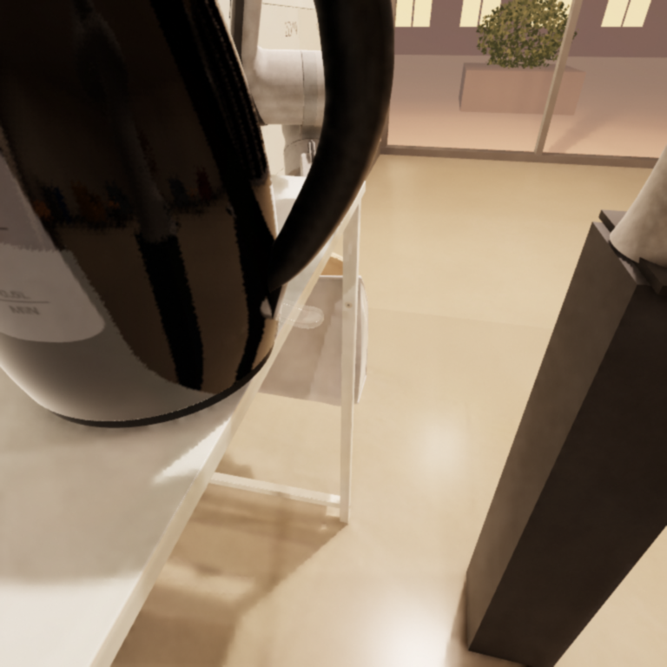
How far away does the spot at pixel (227, 388) sit from the point where this was shot? [centimetres] Roughly is fine.
~23 cm
Which is closer to the camera if you compare the spot at pixel (135, 343) and the spot at pixel (433, 579)?
the spot at pixel (135, 343)
Can you measure the spot at pixel (267, 280) to the spot at pixel (13, 601)? [centimetres] Roughly is fine.
~16 cm
If I'm looking through this camera, how far away is the spot at pixel (13, 601)? [centimetres] Roughly is fine.
~15 cm
How far from the camera would you say the spot at pixel (188, 354) is? [centimetres] Roughly is fine.
~19 cm
Can you tell how far the spot at pixel (167, 592) is from the camera? [centimetres] Roughly is fine.
~87 cm
